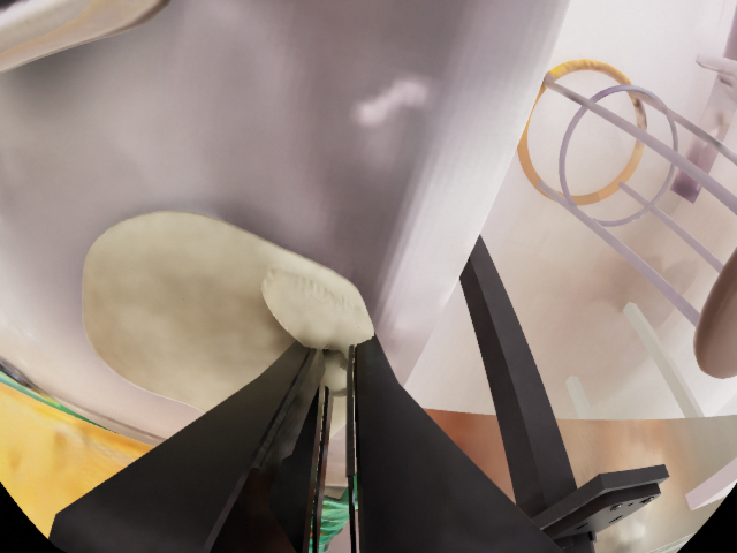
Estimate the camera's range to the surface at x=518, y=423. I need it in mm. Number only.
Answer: 325
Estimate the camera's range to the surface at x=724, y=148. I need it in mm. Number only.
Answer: 394
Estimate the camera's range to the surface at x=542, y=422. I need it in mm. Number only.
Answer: 321
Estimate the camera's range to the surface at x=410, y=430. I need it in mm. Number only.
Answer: 51
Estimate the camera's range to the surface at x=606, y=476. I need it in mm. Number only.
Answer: 185
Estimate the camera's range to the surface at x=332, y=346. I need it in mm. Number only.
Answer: 84
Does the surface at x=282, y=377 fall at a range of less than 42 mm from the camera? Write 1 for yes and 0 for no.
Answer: 0
